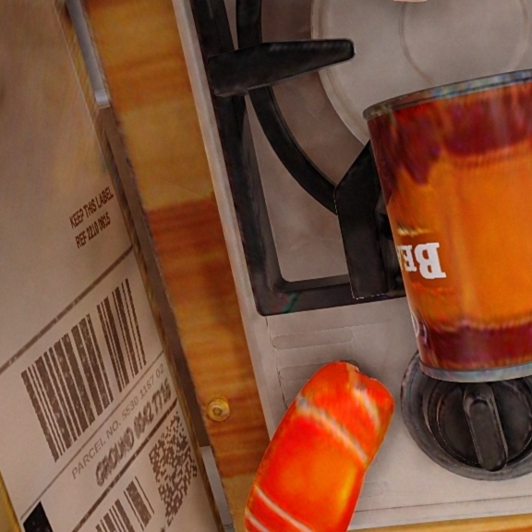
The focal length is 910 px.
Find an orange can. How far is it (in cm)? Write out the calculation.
Location: (514, 247)
Edge pixels: (456, 82), (518, 377)
Span in the image = √((518 - 456)² + (377 - 82)²) = 301 px
Actual span ≈ 6.4 cm
Depth = focal length × actual span / span in the image = 910 × 6.4 / 301 = 19.3 cm
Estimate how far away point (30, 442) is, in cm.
21.4
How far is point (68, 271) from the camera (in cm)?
24.3
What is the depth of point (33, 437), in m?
0.22
